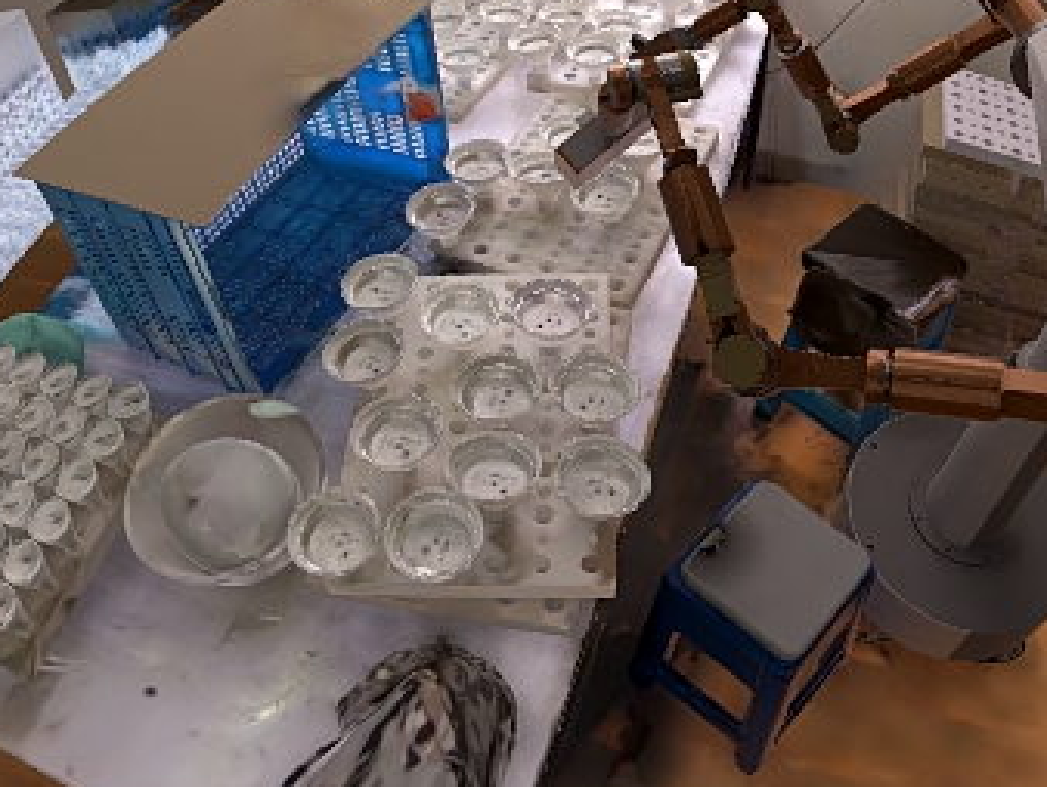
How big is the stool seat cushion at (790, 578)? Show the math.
Physical size ≈ 25.4 cm
Edges: (720, 523), (836, 615)
Apparent size = √((836 − 720)² + (615 − 523)²) = 148 px
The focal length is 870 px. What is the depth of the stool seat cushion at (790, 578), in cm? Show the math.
Depth = focal length × physical size / apparent size = 870 × 25.4 / 148 = 149.3 cm
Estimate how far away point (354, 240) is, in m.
1.52
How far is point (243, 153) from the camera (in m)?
1.04
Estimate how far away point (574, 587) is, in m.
1.06
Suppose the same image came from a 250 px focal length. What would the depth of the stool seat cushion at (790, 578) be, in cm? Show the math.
Depth = focal length × physical size / apparent size = 250 × 25.4 / 148 = 42.9 cm
